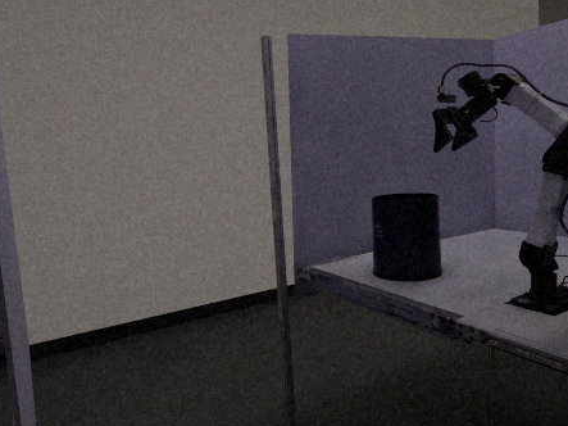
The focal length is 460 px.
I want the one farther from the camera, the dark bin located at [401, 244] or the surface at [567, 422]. the surface at [567, 422]
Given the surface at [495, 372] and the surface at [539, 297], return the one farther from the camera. the surface at [495, 372]
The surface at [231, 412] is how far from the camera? 2.18 m
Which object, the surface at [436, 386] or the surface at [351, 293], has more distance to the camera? the surface at [436, 386]
